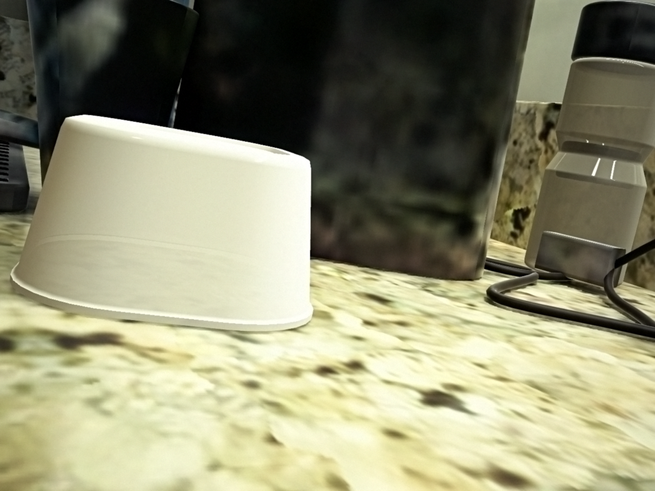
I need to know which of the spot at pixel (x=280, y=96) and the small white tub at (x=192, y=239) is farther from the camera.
The spot at pixel (x=280, y=96).
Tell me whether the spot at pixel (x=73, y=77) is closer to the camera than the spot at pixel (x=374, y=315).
No.
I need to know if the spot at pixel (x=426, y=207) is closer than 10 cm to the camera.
No.
